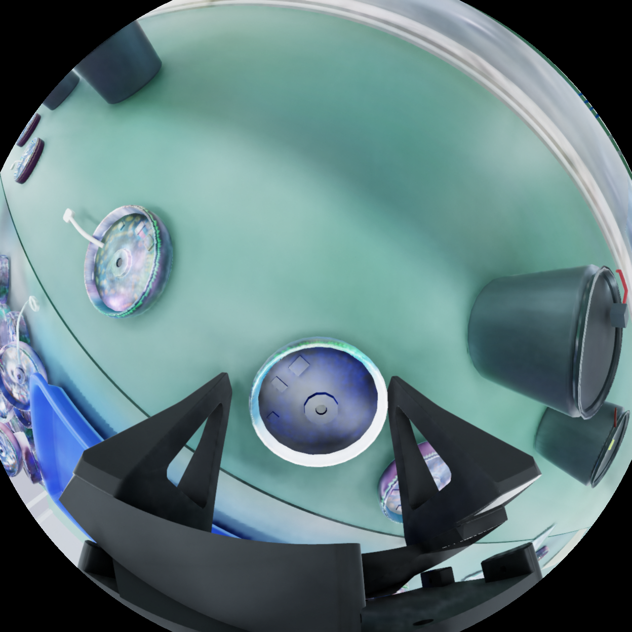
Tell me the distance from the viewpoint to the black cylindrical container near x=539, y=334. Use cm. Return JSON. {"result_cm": 6.4}
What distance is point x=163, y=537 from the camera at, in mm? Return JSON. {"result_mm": 25}
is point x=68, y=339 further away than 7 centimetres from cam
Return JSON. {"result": true}
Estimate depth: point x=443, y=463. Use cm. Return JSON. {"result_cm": 11.2}
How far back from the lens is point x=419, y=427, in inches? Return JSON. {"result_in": 2.9}
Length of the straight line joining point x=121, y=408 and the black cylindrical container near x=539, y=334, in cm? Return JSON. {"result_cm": 22.6}
